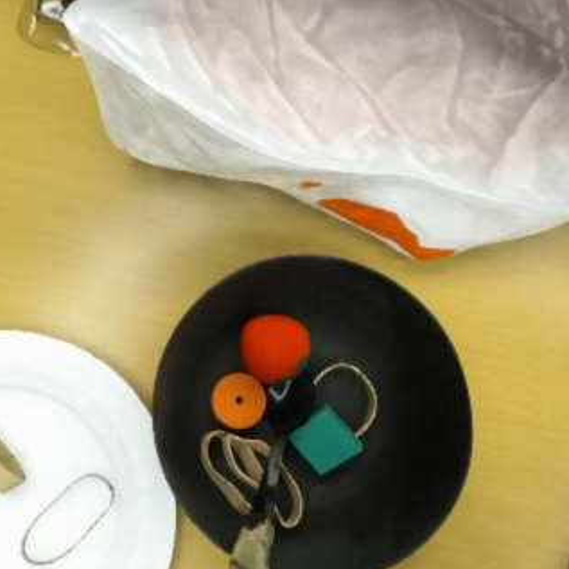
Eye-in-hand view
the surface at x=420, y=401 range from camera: 0.292 m.
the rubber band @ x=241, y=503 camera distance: 0.256 m.
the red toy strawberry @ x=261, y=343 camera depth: 0.269 m.
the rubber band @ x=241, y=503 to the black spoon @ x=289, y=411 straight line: 0.064 m.
